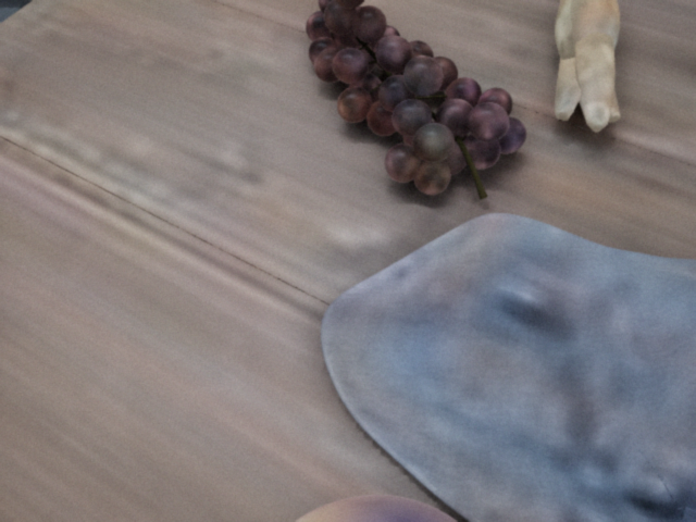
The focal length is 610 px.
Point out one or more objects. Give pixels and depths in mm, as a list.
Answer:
- dark red grapes (437, 153): 271 mm

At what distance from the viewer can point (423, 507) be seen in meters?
0.165

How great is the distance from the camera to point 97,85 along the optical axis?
349 mm

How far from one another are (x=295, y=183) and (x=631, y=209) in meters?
0.158

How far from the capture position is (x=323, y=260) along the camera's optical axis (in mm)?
274

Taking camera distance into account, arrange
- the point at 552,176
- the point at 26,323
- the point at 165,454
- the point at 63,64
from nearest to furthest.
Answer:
the point at 165,454 < the point at 26,323 < the point at 552,176 < the point at 63,64

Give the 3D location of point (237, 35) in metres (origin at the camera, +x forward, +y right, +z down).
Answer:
(0.369, -0.066, -0.135)

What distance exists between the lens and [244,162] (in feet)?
1.016

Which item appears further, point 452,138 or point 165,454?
point 452,138

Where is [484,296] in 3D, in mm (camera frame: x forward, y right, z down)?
(244, 54, 14)

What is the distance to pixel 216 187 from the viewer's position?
0.301 m

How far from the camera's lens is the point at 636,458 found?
204 mm

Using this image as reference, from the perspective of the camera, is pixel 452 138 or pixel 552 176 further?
pixel 552 176

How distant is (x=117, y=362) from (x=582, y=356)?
18.2 cm

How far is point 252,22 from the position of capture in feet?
1.231

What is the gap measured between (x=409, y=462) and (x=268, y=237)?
12.0 centimetres

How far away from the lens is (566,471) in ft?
0.684

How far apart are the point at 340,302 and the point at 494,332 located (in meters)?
0.062
